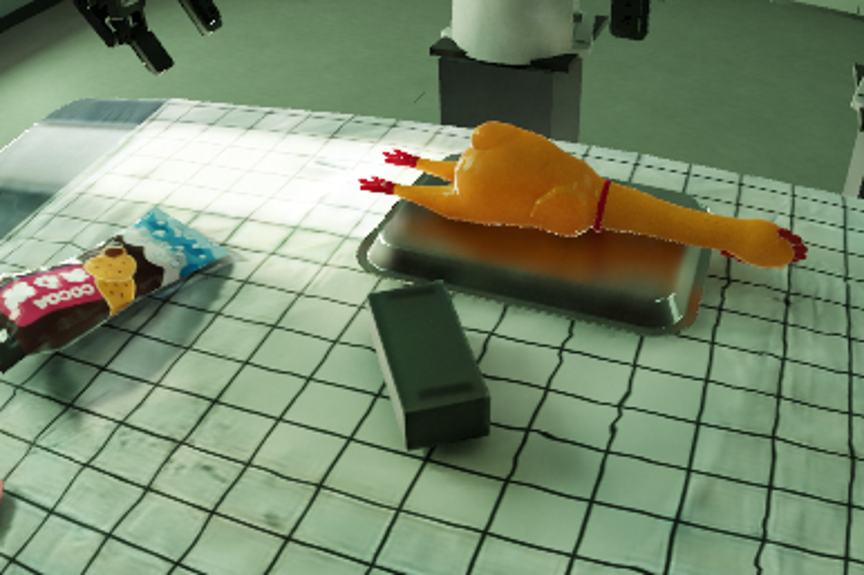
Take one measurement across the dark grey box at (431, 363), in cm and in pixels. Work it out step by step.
True size ~ 5.3 cm
Edge pixels: (385, 378), (471, 351)
Apparent size = sqrt((471 - 385)**2 + (378 - 351)**2) = 90 px
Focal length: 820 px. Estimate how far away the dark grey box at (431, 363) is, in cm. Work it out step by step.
Distance = focal length * true size / apparent size = 820 * 5.3 / 90 = 48.3 cm
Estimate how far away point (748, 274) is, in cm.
58.1
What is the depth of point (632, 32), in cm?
44.0
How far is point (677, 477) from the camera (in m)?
0.44
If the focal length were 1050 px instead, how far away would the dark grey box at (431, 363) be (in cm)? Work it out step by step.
Distance = focal length * true size / apparent size = 1050 * 5.3 / 90 = 61.8 cm
